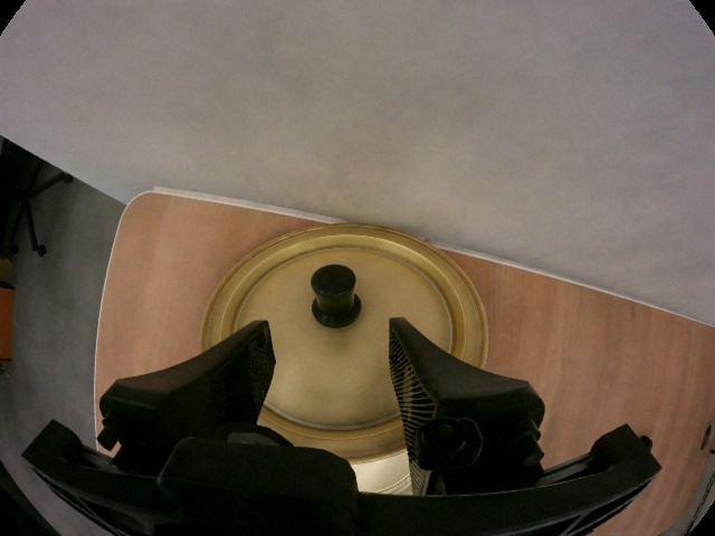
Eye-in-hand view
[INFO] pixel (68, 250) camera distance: 36.4 in
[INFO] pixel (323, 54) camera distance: 2.7 in
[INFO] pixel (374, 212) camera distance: 7.8 in
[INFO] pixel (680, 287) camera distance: 6.0 in
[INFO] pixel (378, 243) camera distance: 8.4 in
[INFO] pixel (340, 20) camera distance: 2.2 in
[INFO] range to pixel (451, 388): 2.1 in
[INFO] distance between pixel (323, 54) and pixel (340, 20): 0.6 in
